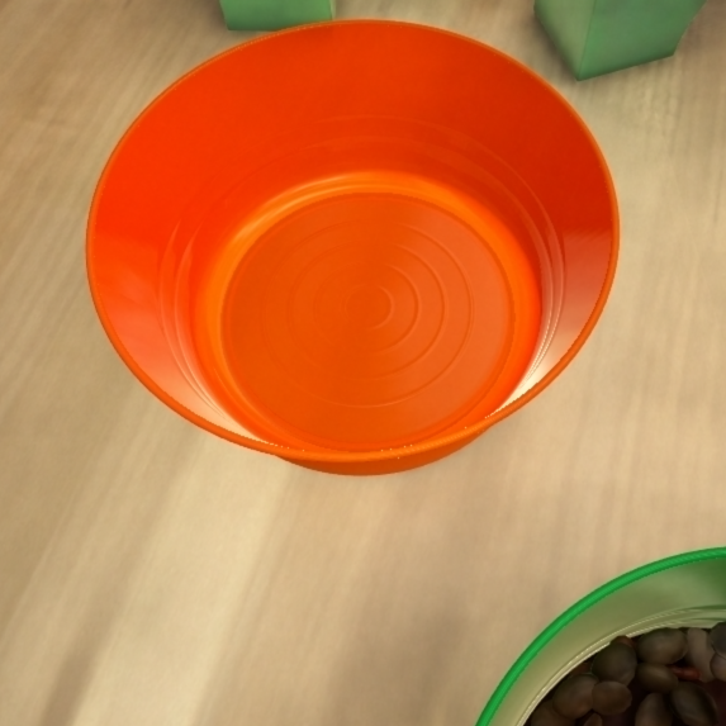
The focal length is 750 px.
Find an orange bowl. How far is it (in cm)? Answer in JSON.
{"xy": [295, 305], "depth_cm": 21.0}
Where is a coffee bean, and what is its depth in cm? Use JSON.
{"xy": [722, 668], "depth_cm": 15.3}
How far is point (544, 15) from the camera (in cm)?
25.7
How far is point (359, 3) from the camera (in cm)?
26.6
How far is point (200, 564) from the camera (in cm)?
18.4
